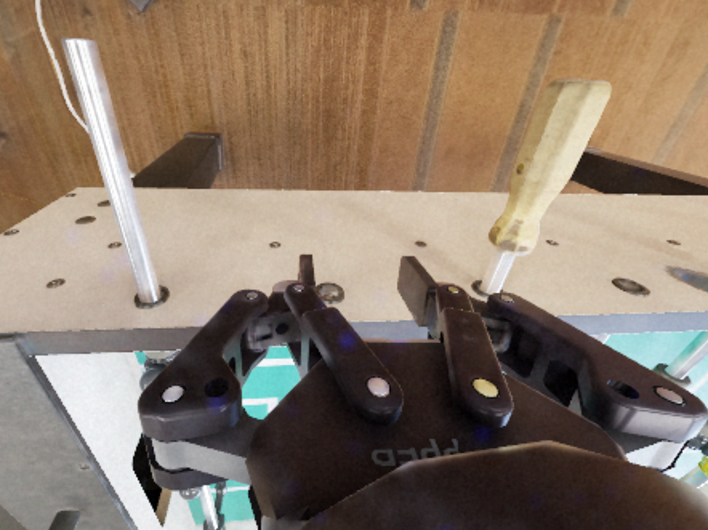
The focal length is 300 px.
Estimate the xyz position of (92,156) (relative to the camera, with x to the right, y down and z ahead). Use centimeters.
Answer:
(-84.8, -35.0, 80.2)

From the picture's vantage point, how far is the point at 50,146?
2.481ft

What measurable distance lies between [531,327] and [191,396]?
0.363 ft

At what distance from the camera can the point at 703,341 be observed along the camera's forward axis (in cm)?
42.9

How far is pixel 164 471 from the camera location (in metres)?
0.07

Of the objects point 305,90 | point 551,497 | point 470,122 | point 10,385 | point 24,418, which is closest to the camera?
point 551,497

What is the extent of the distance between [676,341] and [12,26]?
1563mm

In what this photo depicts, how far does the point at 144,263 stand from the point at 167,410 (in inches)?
7.27

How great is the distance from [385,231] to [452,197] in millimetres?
189

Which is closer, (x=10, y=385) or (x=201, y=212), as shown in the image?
(x=10, y=385)

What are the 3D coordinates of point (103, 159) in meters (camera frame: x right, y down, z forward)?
(-0.156, -0.065, 0.155)

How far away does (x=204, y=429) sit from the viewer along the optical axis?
0.07 m

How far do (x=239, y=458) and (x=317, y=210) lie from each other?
36.7 cm

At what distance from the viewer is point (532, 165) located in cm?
23.2

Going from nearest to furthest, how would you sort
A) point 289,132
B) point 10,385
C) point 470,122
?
point 10,385, point 289,132, point 470,122

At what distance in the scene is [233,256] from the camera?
29.3cm

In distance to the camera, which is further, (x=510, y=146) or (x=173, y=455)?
(x=510, y=146)

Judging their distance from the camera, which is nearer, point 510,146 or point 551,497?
point 551,497

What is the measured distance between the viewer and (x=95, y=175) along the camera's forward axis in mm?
835

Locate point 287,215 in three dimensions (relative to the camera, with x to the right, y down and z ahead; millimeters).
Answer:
(-99, -70, 388)

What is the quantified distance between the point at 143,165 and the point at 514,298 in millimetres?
1109

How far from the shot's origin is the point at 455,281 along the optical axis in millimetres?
315

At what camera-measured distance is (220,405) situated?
2.70 inches
